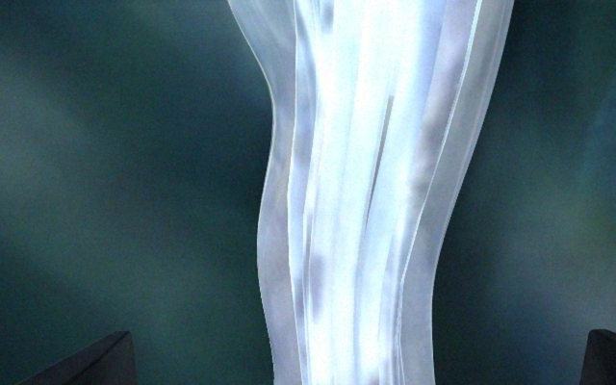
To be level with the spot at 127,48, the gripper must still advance 6.6 centimeters.
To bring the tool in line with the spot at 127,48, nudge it left.
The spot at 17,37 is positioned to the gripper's left.
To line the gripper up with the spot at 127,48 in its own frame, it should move 5.2 centimeters left and 4.1 centimeters up.
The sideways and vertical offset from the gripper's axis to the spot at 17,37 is 7.8 centimeters left and 4.4 centimeters up.
